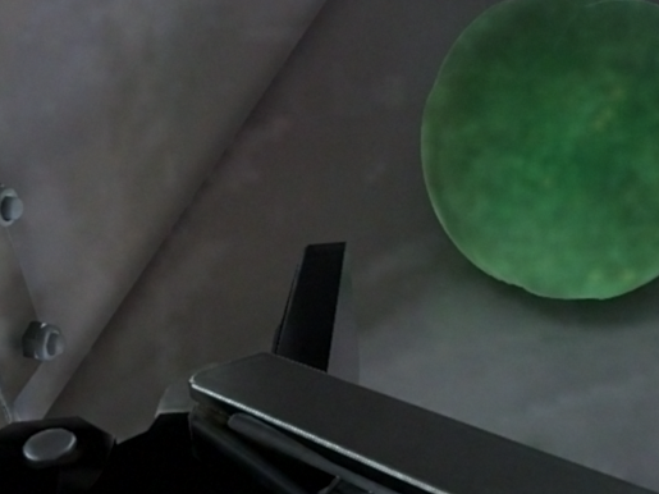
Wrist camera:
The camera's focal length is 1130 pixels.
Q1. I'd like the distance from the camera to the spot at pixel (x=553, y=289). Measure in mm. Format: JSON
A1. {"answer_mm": 219}

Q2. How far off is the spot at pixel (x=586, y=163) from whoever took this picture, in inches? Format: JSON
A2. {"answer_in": 8.0}

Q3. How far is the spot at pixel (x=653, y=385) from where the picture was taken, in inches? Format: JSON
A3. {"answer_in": 8.5}

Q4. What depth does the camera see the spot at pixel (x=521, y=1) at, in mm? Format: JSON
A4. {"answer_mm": 224}

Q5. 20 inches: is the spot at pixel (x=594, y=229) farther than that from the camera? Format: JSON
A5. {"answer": false}

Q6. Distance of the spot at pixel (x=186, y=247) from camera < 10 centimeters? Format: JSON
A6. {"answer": false}

